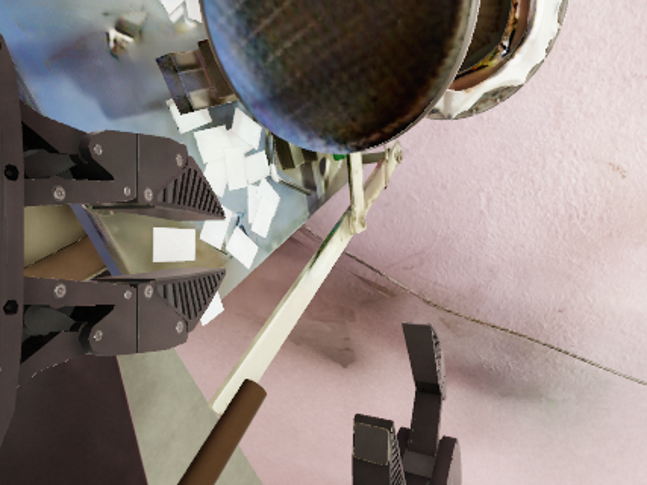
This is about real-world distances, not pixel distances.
Input: From pixel x=278, y=3, how far is pixel x=450, y=64? Tell me briefly.
Output: approx 3.4 centimeters
Input: Is it pixel x=406, y=434 or pixel x=21, y=282 that's farther from the camera? Tell me briefly.
Output: Pixel x=406, y=434, by depth.
Input: nearer the camera? pixel x=278, y=3 or pixel x=147, y=196
Answer in a sentence.
Output: Pixel x=278, y=3 is closer to the camera.
Input: How far into the scene is pixel x=82, y=358, counting from the camera? Answer in a sentence.
Output: The camera is 63.3 centimeters from pixel x=82, y=358.
Input: Measure the straight-line distance from pixel x=406, y=434 to pixel x=21, y=282. Tell me briefly.
Output: 35.3 centimeters or so.
